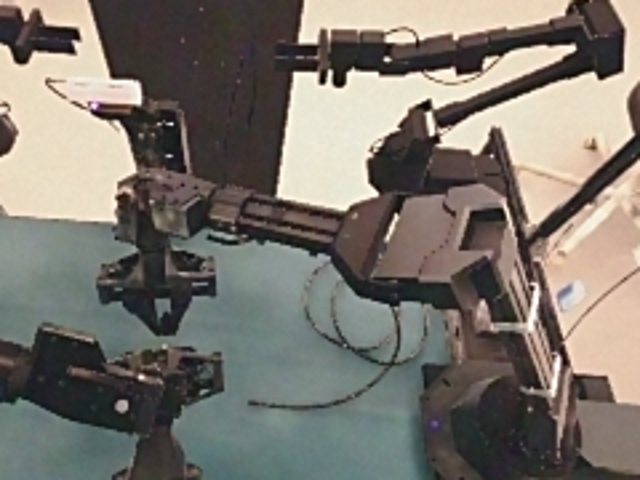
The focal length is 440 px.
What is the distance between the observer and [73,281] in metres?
0.659

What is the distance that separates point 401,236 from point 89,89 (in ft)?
1.277

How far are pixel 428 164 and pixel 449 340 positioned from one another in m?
0.307

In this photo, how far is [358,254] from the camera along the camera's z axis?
1.228ft

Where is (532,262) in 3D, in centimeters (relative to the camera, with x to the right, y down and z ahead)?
(34.4, 4.7, 81.8)

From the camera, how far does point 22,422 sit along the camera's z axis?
531 mm

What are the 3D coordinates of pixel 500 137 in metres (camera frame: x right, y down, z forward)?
(0.343, -0.197, 0.987)

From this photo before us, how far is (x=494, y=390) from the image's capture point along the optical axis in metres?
0.584

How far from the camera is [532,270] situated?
81.0cm

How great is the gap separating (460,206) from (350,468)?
1.355 feet

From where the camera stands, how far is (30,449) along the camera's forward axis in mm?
516

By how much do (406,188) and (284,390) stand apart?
432 mm

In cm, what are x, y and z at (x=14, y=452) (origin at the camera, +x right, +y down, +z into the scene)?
(-42.0, 29.1, 51.0)

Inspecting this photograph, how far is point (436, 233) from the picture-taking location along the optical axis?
36.5 cm

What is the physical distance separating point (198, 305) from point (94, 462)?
0.889ft

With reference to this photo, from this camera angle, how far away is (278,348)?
66.6 centimetres

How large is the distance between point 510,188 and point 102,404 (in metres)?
0.813

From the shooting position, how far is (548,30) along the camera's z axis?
664 mm
